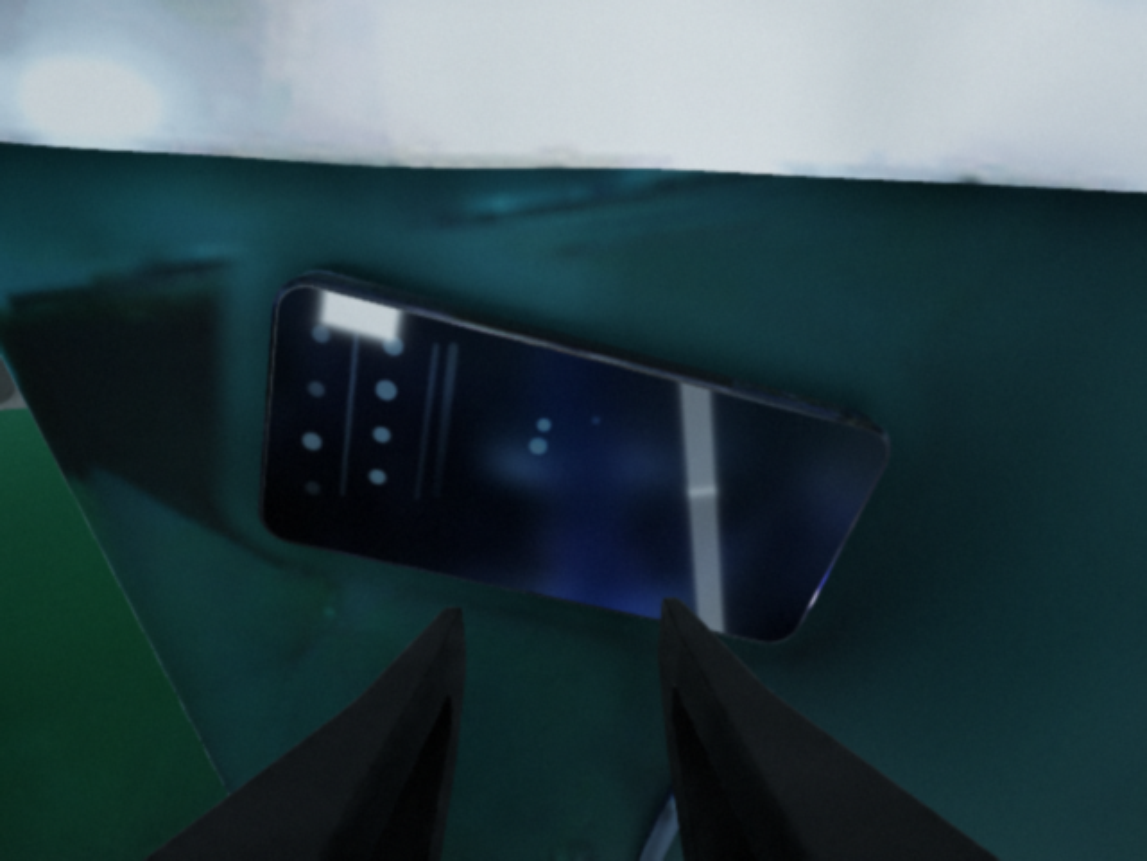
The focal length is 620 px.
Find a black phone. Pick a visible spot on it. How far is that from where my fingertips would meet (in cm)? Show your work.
Where the fingertips would meet: pixel (561, 630), depth ≈ 11.3 cm
Black phone: pixel (552, 445), depth ≈ 16.4 cm
Forward = object depth − fingertip depth = 16.4 − 11.3 = 5.1 cm
Right of the fingertips ≈ -0.3 cm
Down from the fingertips ≈ -3.2 cm
Total distance = √(forward² + right² + down²) = √(5.1² + (-0.3)² + (-3.2)²) = 6.0 cm
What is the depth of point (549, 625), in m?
0.204
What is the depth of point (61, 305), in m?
0.160
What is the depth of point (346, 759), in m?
0.066
